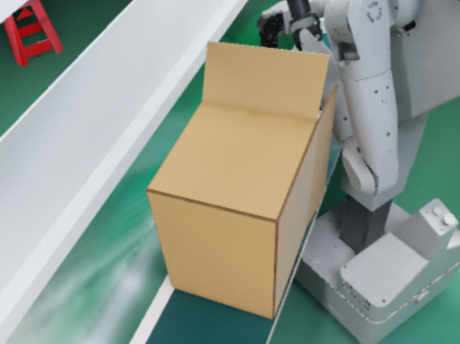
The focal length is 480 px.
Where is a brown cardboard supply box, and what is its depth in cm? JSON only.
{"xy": [240, 165], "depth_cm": 108.0}
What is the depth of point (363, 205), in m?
1.717
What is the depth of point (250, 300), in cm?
126.0
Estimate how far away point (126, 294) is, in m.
1.408
